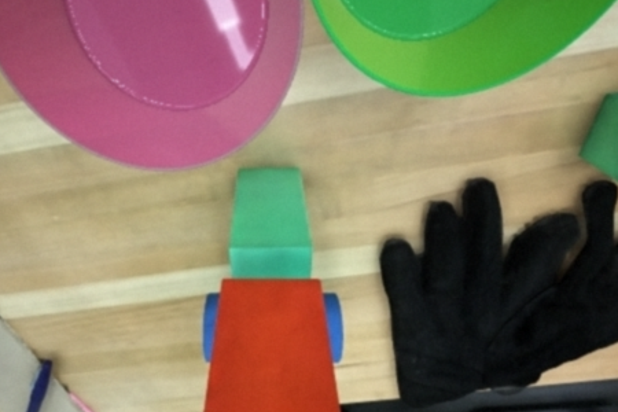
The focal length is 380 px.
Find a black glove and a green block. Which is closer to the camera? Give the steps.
Black glove: pixel (448, 313), depth ≈ 28.1 cm
Green block: pixel (257, 225), depth ≈ 17.8 cm
Compare the depths: 17.8 < 28.1
Closer: green block
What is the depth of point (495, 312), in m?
0.282
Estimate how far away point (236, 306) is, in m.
0.127
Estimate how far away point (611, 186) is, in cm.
22.4
